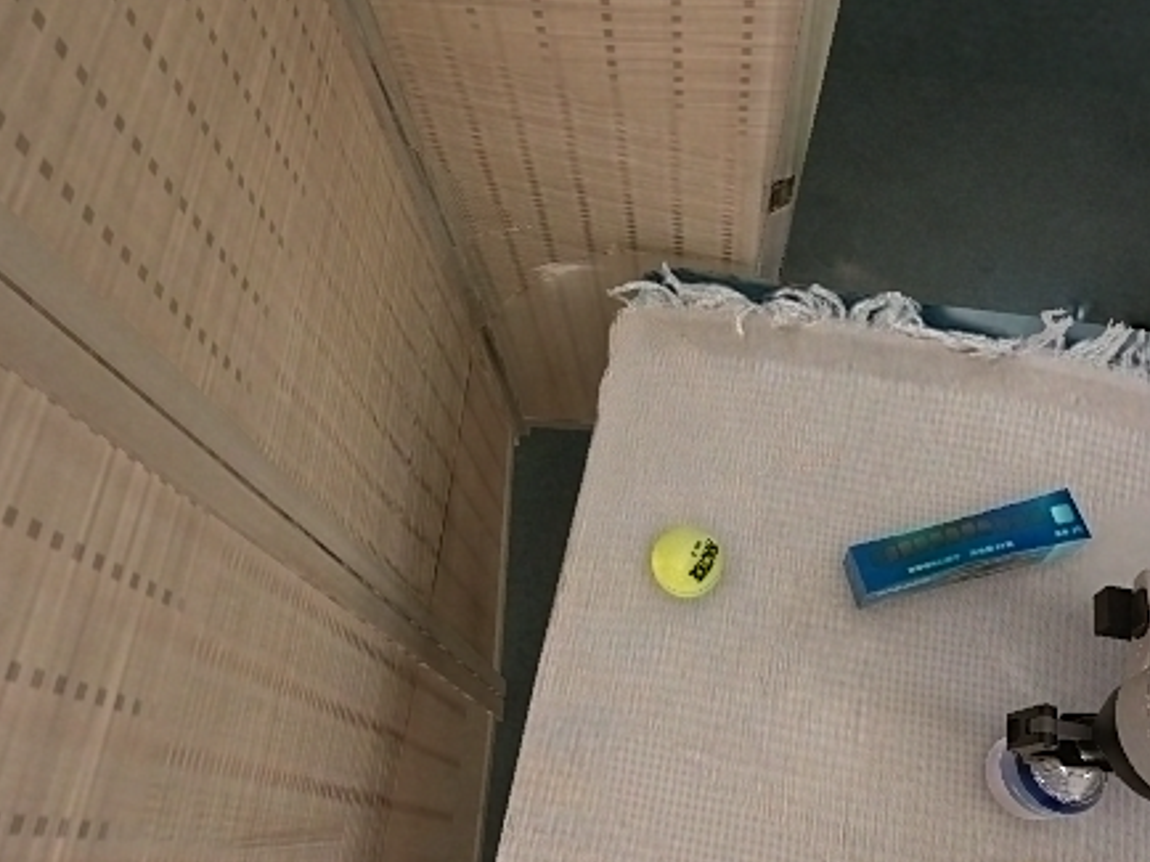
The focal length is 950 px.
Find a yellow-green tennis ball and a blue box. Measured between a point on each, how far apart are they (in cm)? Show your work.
Yellow-green tennis ball: pixel (687, 568), depth: about 84.4 cm
Blue box: pixel (1053, 515), depth: about 84.8 cm
Offset across the image: about 33.1 cm
Depth offset = 84.8 - 84.4 = 0.4 cm
Distance = sqrt(offset across the image^2 + depth offset^2) = sqrt(33.1^2 + 0.4^2) = 33.1 cm
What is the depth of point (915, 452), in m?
0.947
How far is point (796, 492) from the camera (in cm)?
93.7
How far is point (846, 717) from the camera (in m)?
0.837
